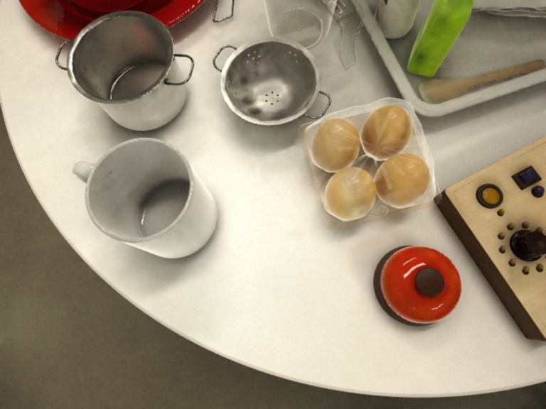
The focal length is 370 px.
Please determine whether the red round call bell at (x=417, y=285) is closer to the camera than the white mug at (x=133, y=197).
Yes
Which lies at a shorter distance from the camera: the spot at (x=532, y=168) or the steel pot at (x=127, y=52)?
The spot at (x=532, y=168)
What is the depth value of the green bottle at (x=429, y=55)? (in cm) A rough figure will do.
Roughly 36 cm
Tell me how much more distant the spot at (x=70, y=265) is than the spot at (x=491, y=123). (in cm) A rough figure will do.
Roughly 72 cm
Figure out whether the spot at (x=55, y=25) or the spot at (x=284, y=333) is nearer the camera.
The spot at (x=284, y=333)
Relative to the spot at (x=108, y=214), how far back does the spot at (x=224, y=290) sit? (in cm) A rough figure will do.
Roughly 5 cm
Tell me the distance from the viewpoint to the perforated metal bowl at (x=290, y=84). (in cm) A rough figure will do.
Roughly 39 cm
